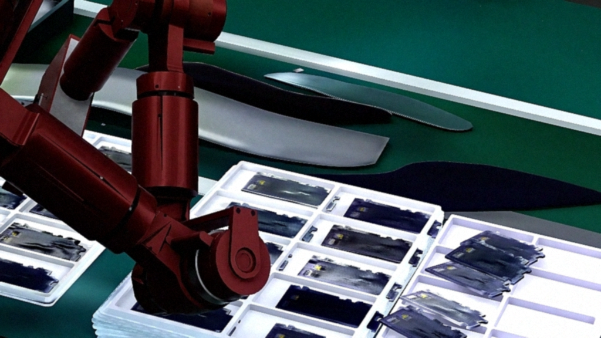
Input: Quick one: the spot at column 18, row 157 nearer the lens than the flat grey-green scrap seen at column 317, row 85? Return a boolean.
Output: True
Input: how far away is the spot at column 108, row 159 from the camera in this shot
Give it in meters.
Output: Approx. 2.03 meters.
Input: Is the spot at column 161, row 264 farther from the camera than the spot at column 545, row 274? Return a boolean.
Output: False
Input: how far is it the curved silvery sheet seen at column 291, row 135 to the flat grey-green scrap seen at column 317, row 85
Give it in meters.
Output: Approx. 0.18 meters.
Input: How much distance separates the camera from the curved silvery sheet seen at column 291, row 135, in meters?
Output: Approx. 2.80 meters.
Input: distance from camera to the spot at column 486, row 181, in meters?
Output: Approx. 2.76 meters.
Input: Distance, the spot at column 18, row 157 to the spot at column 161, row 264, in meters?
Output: Approx. 0.18 meters.
